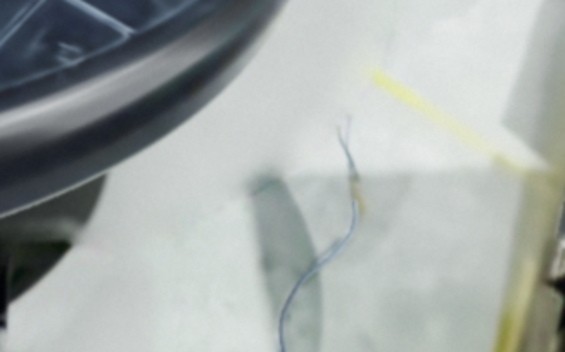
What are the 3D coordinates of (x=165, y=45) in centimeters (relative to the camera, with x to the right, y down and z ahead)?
(-7.1, -7.1, 27.0)

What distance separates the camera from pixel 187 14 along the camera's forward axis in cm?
28.9

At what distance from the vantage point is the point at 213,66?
30.1cm

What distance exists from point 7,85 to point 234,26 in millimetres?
146

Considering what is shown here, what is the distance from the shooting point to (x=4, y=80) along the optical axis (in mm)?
215

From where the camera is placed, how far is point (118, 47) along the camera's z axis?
0.255 metres

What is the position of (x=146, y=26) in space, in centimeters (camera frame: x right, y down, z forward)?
(-8.2, -8.2, 27.1)

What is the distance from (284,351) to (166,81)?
785 millimetres

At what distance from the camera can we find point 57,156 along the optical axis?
227 millimetres

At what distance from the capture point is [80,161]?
24.4 cm

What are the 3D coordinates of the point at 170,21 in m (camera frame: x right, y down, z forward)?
(-0.070, -0.087, 0.281)

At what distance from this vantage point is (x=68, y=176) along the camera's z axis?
24.6 centimetres

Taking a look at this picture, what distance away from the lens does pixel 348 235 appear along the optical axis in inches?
45.46

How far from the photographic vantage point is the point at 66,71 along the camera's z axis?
0.764 ft
